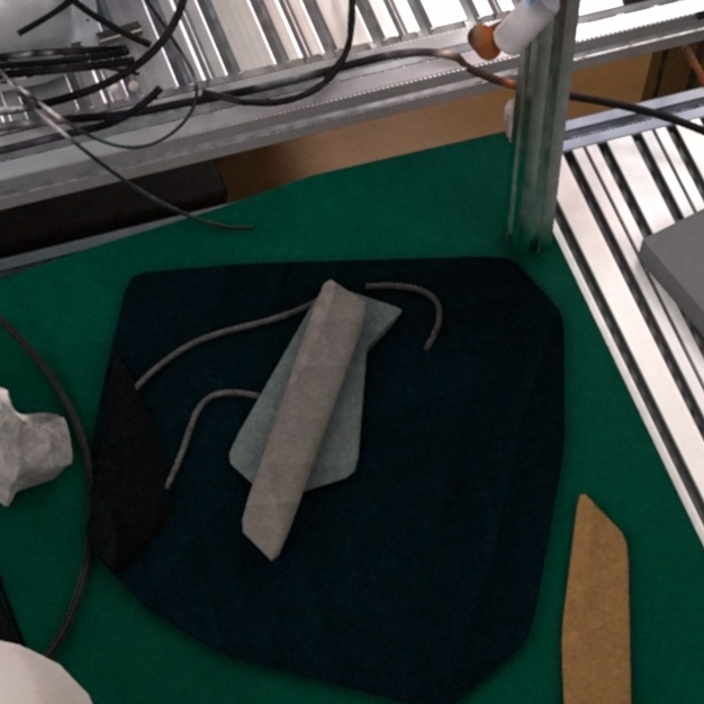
How far off is the tan strip at (604, 596) from whoever took this picture? Round it. Say it as you would aloud.
eight feet
Say the depth of the beige-grey strip at (296, 454). Round it. Say it as you would aloud.
eight feet
depth of the black rag at (113, 516)
Round it. Say it as you would aloud.
eight feet
Which is the closer of the two, point (384, 551) or point (28, 662)?
point (28, 662)
Give the depth of point (399, 17) relative to the camera. Round it. Say it as you would aloud.
nine feet
